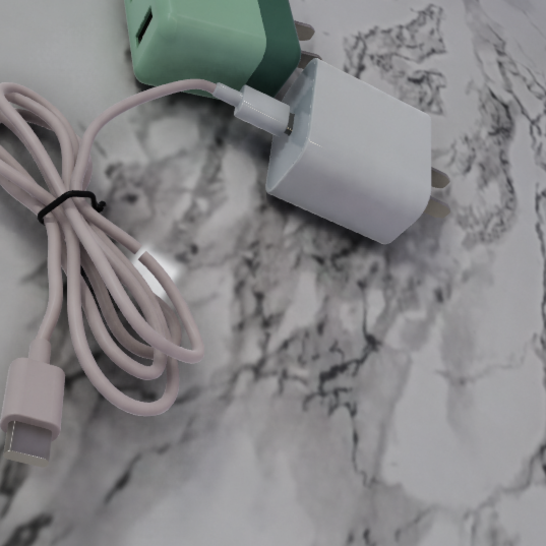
Give the 3D distance separating the pink usb cable seen at (76, 185) and pixel (237, 498). Report lengths in inches.

About 3.3 inches.

20 inches — is the usb plug seen at (246, 106) closer than that to the camera?

Yes

how far away is the pink usb cable seen at (76, 185) from the camera in this shot
Report lengths in inches.

Close to 7.6 inches.

